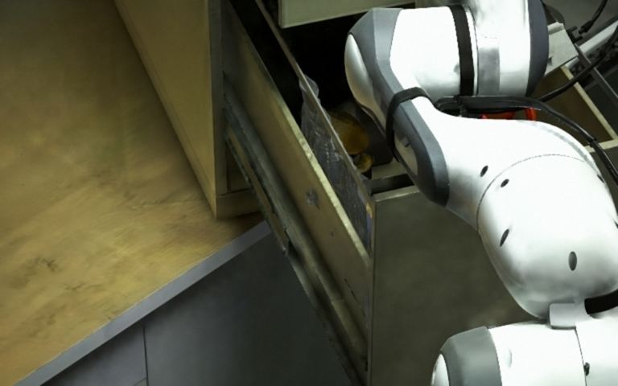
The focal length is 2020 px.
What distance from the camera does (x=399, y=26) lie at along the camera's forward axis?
1.815 m

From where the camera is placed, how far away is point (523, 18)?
5.975ft

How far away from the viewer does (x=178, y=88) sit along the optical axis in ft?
8.537

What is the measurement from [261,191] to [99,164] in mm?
367

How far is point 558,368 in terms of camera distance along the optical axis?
5.032 ft

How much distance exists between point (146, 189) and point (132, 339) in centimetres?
21.0

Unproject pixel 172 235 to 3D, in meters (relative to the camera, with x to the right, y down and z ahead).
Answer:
(-0.170, 0.053, 2.525)

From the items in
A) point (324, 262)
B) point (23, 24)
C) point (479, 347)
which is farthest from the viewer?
point (23, 24)

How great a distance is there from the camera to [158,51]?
8.765ft

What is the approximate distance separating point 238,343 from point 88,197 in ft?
0.943

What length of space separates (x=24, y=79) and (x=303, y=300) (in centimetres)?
48.9

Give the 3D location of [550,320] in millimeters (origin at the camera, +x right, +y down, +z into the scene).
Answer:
(186, 98, 1557)

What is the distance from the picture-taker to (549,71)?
197.2 cm

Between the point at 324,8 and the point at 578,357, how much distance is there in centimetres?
67.3

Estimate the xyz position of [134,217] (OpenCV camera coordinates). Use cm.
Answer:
(-22.0, 3.1, 255.1)

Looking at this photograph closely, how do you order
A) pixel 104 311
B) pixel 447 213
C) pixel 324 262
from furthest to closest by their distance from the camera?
pixel 104 311
pixel 324 262
pixel 447 213

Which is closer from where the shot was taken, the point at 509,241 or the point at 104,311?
the point at 509,241

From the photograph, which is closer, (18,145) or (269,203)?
(269,203)

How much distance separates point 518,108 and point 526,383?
393 millimetres

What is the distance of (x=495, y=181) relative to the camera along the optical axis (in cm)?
161.8

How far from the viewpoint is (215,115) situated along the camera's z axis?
96.00 inches

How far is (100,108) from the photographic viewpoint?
2723 millimetres
